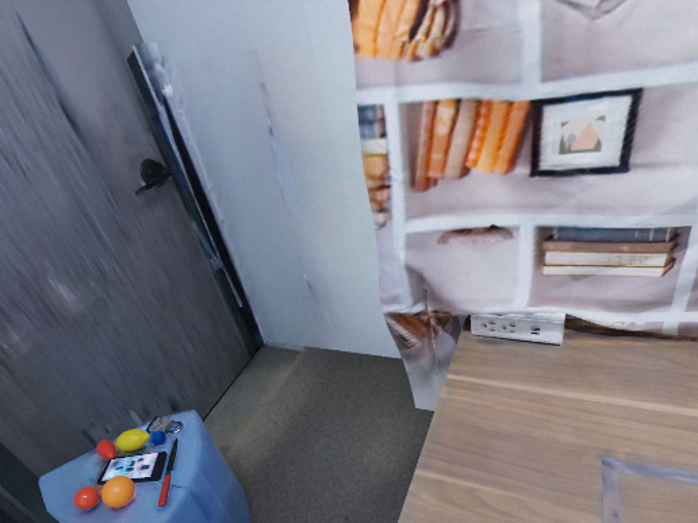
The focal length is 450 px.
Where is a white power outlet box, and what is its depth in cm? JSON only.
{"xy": [525, 327], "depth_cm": 69.4}
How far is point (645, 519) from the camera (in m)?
0.47
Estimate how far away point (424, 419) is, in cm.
171.8
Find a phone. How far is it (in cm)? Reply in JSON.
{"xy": [142, 473], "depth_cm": 117.0}
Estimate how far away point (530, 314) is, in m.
0.69
